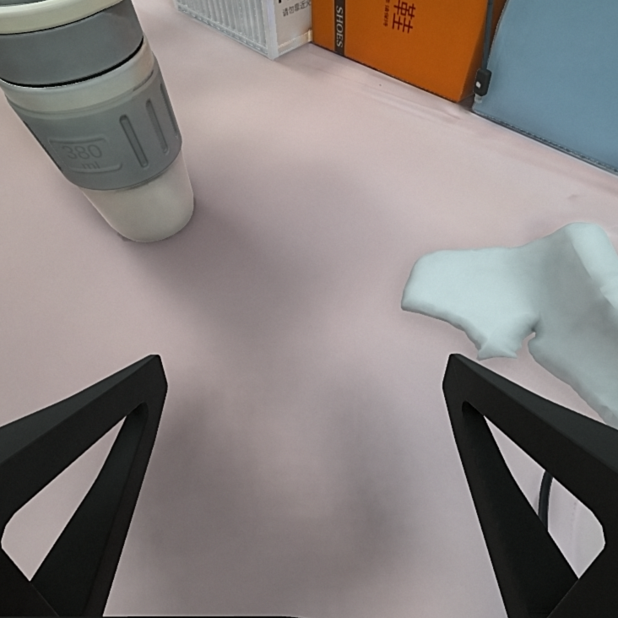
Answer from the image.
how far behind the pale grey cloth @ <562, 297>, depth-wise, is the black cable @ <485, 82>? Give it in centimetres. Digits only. 13.2
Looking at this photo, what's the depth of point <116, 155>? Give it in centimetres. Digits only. 20.5
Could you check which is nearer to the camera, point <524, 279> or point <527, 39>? point <524, 279>
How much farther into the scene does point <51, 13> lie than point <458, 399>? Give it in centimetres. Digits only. 4.3
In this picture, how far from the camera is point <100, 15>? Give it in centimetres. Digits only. 16.3
